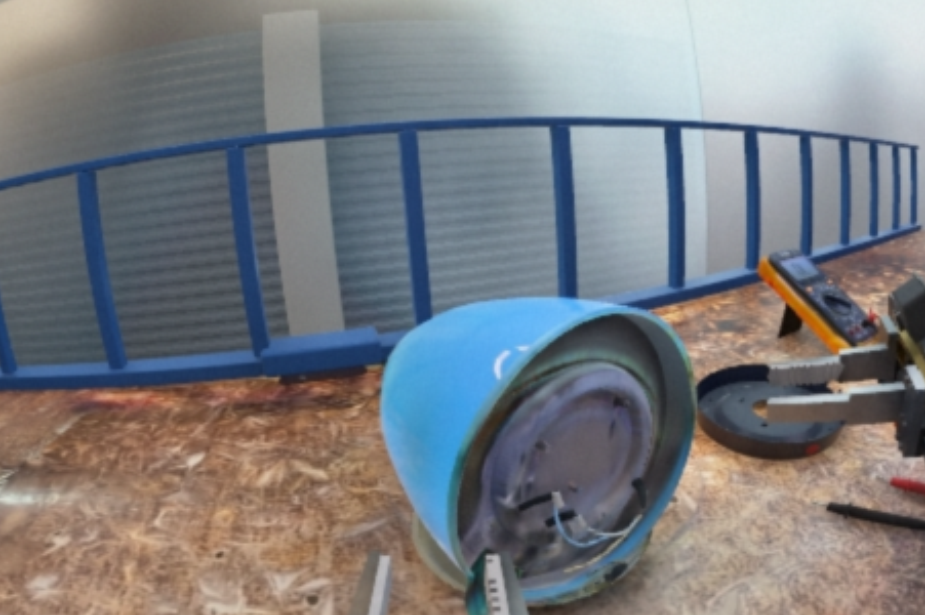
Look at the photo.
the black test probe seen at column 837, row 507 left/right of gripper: right
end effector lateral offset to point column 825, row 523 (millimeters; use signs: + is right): +250
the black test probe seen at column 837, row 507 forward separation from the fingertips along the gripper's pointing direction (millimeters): 70
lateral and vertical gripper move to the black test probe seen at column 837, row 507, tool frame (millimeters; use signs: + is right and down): [+260, +72]
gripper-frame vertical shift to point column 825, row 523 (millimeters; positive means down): +82
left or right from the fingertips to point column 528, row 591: right
